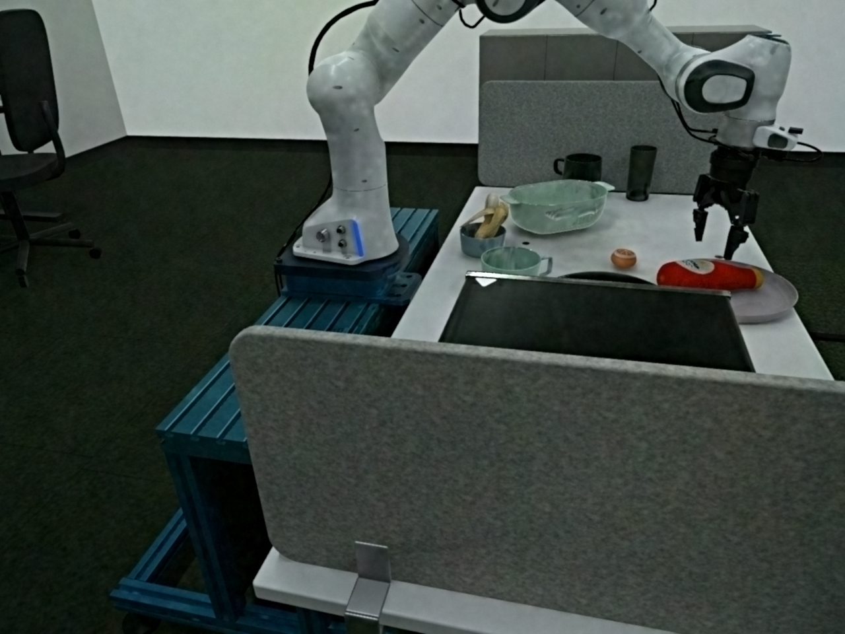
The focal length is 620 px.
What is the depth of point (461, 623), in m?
0.660
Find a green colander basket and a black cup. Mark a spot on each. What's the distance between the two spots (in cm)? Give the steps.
Green colander basket: at (542, 217), depth ≈ 154.2 cm
Black cup: at (643, 177), depth ≈ 177.1 cm
Offset across the image ≈ 36.6 cm
Depth offset = 177.1 - 154.2 = 22.9 cm
Straight-line distance = sqrt(offset across the image^2 + depth offset^2) = sqrt(36.6^2 + 22.9^2) = 43.2 cm
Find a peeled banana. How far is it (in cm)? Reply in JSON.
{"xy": [500, 214], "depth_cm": 147.3}
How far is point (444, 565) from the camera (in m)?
0.674
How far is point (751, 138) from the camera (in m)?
1.086
